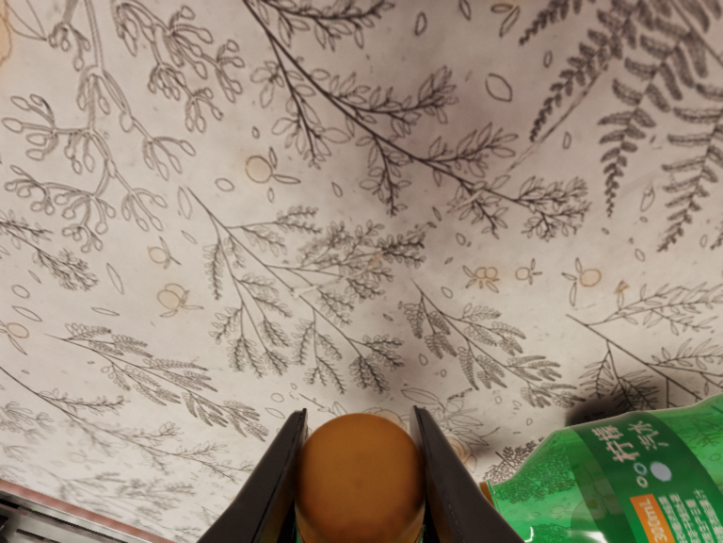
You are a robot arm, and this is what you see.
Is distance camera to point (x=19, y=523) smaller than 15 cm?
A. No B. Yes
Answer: A
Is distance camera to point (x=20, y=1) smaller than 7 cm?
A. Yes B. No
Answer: B
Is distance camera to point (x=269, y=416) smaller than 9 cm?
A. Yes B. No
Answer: B
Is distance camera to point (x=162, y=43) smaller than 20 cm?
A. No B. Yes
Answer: B
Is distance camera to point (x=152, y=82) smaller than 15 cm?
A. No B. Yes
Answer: B
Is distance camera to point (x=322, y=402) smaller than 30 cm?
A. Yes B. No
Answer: A
